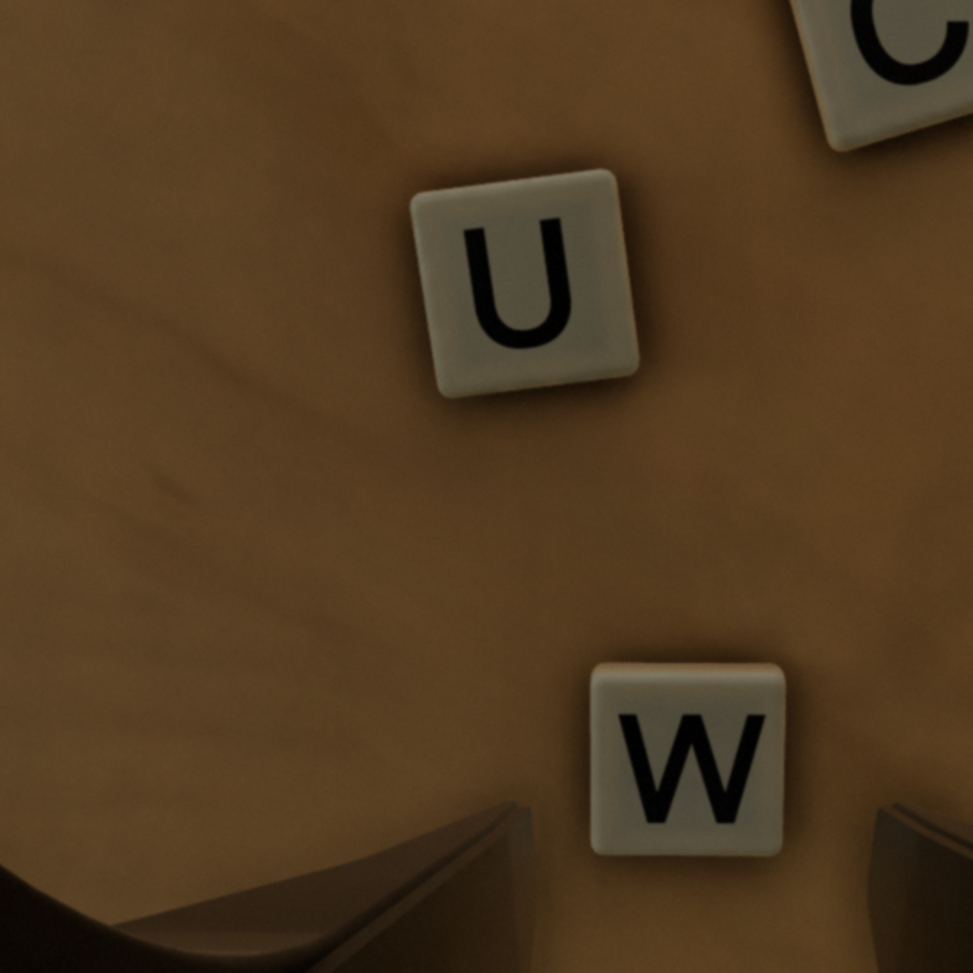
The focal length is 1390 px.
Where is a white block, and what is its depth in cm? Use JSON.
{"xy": [724, 722], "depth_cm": 13.3}
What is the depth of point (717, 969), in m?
0.142
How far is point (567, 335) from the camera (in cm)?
12.7
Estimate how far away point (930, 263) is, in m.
0.130
